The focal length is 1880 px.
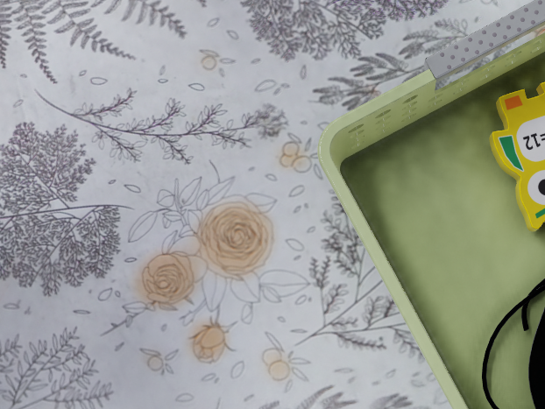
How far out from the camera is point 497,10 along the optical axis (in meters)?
0.984

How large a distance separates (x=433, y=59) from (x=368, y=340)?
160 mm

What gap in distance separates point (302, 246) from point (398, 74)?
0.337 ft

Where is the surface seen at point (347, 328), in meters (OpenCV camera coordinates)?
(0.039, 0.064, 0.971)

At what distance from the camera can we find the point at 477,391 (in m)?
0.965

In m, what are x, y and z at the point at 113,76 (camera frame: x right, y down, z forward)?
(-0.083, -0.067, 0.987)

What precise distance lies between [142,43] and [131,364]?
168mm

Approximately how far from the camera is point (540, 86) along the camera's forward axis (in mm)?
960

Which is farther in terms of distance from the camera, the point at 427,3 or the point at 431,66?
the point at 427,3

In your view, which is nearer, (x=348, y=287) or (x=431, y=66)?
(x=431, y=66)

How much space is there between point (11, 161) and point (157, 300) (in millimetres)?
106

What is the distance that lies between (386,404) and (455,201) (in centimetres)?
11.0

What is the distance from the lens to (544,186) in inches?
37.52

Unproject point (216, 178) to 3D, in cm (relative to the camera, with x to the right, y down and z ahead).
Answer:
(-2.9, -1.4, 98.0)

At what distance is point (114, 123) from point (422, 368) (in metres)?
0.204

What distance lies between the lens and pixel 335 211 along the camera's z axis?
0.977 meters

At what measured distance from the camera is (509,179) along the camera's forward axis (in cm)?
97.4

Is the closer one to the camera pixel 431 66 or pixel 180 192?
pixel 431 66

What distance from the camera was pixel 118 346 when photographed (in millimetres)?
974

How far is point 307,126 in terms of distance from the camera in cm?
98.2

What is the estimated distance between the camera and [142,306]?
975mm
